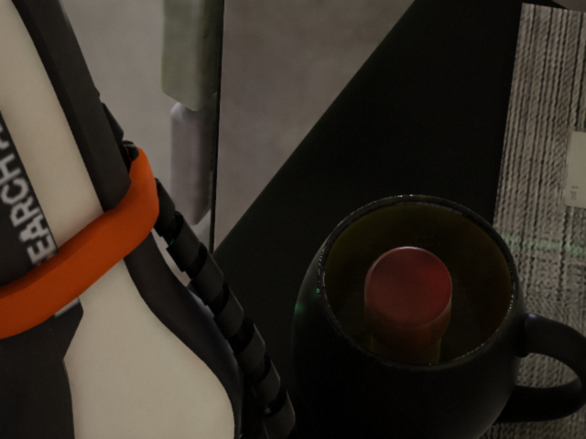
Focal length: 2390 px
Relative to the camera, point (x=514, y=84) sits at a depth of 1.229 m.
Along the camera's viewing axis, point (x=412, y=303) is 1.012 m out.
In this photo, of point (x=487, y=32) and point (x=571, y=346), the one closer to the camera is point (x=571, y=346).
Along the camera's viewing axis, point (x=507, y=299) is 1.088 m out.
